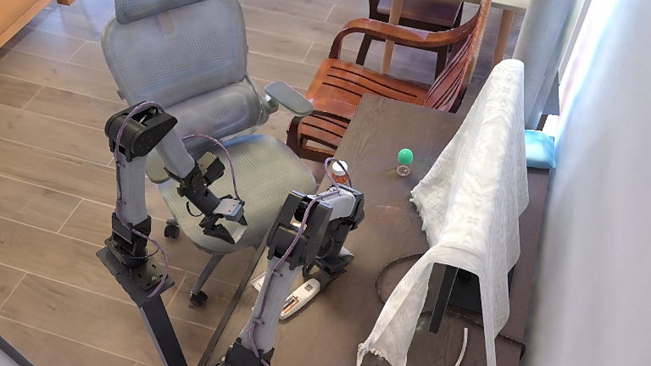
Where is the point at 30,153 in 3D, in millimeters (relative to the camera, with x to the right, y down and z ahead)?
(-1371, -136, 2859)

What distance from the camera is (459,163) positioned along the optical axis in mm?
1434

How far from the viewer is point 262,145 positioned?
7.549ft

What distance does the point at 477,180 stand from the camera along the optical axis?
1154mm

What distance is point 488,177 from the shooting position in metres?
1.160

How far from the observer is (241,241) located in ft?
6.706

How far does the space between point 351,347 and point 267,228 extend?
2.382 ft

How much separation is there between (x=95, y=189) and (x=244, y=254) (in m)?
0.771

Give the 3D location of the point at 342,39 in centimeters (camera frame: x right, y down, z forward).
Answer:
(7.4, -64.3, 274.8)

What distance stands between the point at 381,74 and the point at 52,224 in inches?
61.56

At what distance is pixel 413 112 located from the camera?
1964 millimetres

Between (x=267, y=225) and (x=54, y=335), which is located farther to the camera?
(x=54, y=335)

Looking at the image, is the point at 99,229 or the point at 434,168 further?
the point at 99,229

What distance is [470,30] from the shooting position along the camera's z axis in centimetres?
242.6

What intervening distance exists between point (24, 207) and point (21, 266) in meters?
0.309

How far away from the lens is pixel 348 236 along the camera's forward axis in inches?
64.76

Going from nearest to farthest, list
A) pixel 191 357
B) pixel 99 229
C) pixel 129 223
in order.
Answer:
pixel 129 223
pixel 191 357
pixel 99 229

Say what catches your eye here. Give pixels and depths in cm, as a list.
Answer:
- white fringed cloth (472, 185): 114.7 cm
- small white remote control (302, 298): 149.9 cm
